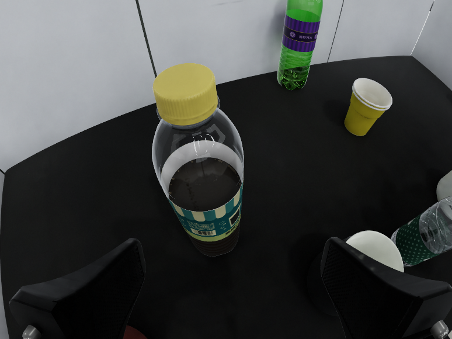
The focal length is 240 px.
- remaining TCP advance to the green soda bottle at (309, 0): 257mm
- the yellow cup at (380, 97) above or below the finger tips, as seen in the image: above
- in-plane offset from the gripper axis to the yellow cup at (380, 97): right by 264mm and up by 106mm
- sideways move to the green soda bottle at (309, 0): right by 119mm
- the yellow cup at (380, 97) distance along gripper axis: 285mm
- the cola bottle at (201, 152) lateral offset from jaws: left by 17mm
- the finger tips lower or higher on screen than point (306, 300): higher
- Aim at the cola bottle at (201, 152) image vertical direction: up
